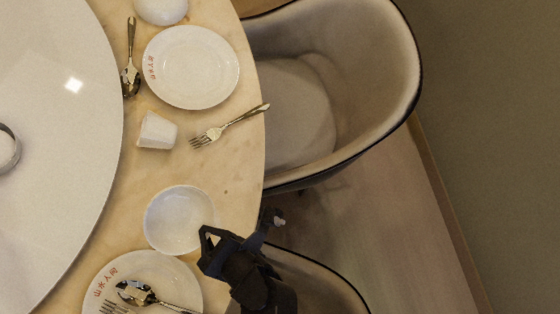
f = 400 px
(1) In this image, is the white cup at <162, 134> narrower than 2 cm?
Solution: no
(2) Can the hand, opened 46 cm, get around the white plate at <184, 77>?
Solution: yes
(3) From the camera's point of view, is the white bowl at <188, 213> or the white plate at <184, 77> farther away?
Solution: white plate
